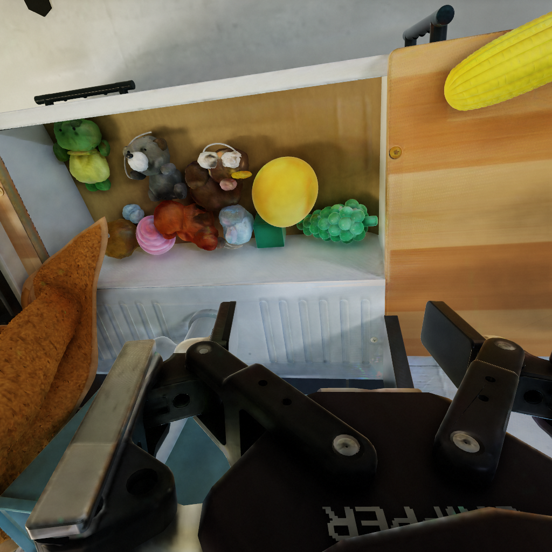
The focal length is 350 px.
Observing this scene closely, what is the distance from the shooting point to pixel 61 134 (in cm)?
33.5

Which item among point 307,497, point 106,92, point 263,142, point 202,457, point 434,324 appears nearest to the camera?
point 307,497

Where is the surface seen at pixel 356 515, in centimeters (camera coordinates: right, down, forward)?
(1.5, 4.4, 6.5)

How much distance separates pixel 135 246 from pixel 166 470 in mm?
371

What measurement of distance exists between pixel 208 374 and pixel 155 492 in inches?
1.48

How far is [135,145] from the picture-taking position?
0.331m

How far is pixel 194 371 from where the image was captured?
10.8 cm

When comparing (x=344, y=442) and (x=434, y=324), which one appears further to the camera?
(x=434, y=324)

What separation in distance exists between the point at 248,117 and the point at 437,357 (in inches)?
10.75

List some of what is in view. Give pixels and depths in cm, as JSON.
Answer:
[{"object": "green toy food", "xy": [321, 223], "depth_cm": 35.5}, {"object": "light blue toy", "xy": [133, 212], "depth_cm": 39.2}, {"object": "brown toy animal", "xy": [217, 188], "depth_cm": 34.4}, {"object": "grey plush toy", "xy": [151, 150], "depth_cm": 33.0}, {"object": "plush frog", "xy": [73, 138], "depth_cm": 33.5}, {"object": "red toy", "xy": [200, 225], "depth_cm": 37.0}]

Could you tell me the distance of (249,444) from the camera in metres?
0.099

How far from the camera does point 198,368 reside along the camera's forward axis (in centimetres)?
10.6

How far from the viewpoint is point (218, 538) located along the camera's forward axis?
0.205ft

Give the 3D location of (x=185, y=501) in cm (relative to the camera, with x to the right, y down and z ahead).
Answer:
(-6.0, 14.9, 23.3)

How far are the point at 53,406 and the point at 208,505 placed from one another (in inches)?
12.61

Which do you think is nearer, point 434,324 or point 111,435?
point 111,435

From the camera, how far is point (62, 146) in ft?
1.129

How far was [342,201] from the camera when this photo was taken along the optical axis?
0.370m
